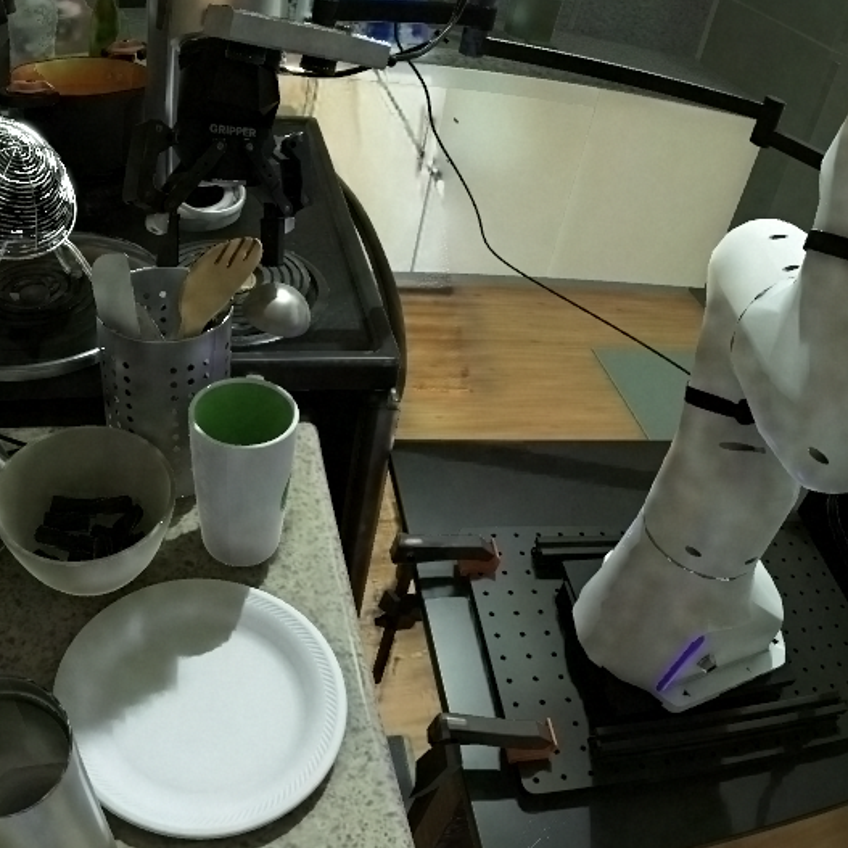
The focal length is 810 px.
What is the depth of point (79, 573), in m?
0.56
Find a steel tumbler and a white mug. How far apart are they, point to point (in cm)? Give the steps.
Steel tumbler: pixel (45, 821), depth ≈ 33.3 cm
White mug: pixel (230, 440), depth ≈ 67.0 cm
Gap across the image ≈ 18.9 cm
Depth gap = 67.0 - 33.3 = 33.7 cm
Total distance = √(gap across the image² + depth gap²) = √(18.9² + 33.7²) = 38.6 cm
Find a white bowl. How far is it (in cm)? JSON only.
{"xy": [152, 483], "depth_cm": 66.5}
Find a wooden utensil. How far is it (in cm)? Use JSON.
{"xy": [203, 303], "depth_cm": 59.2}
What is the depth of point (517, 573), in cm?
81.3
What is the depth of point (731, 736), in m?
0.70
